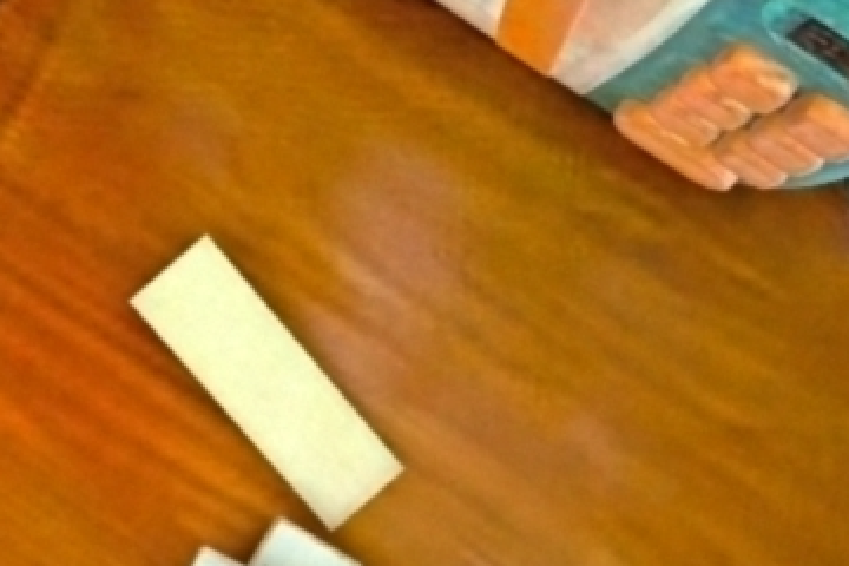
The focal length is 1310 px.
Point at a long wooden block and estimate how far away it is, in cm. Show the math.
Location: (295, 444)
Edge pixels: (167, 267), (367, 500)
Size in pixels = √((367 - 167)² + (500 - 267)²) = 307 px
Actual size ≈ 9.1 cm
Distance from the camera = focal length × actual size / size in pixels = 1310 × 9.1 / 307 = 38.8 cm
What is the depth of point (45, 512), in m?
0.389
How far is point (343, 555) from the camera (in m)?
0.387
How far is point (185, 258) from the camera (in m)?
0.368
